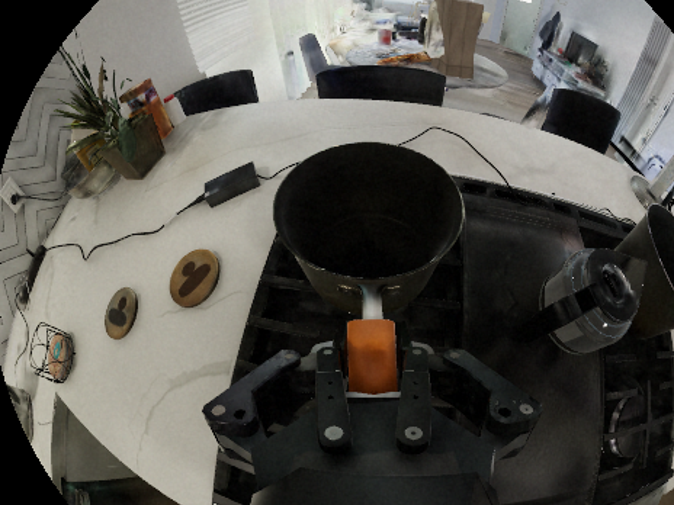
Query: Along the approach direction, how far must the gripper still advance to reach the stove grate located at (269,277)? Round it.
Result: About 0.15 metres.
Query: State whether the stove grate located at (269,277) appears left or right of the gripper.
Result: Left, judging by the image.
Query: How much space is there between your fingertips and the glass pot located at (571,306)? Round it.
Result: The fingertips are 0.19 metres from the glass pot located at (571,306).
